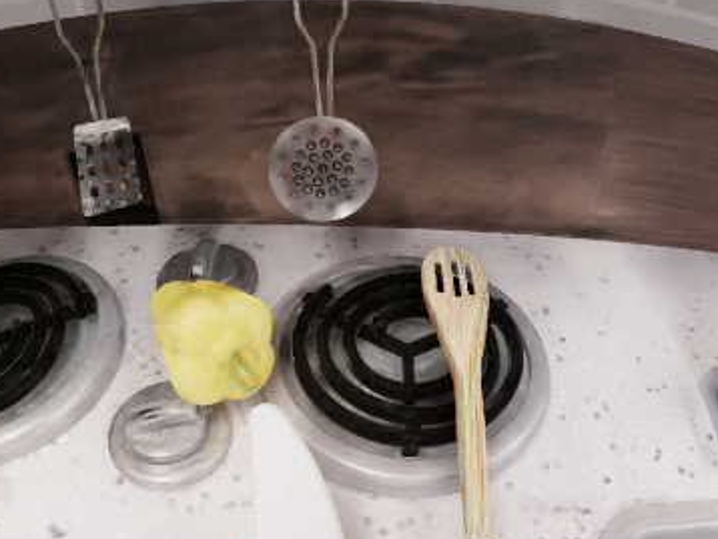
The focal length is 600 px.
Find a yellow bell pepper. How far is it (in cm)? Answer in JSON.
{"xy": [235, 337], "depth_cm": 23.0}
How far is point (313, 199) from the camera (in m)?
0.253
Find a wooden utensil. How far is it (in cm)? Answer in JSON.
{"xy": [462, 353], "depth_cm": 24.6}
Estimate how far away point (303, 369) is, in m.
0.249
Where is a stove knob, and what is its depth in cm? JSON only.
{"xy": [171, 433], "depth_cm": 23.8}
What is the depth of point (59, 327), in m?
0.271
